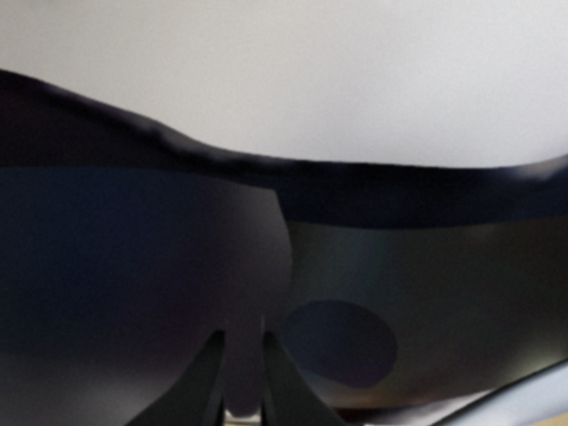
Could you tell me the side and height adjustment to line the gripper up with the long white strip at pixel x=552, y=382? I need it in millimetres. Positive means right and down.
(110, 46)
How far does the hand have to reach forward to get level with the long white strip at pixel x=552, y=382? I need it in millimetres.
37
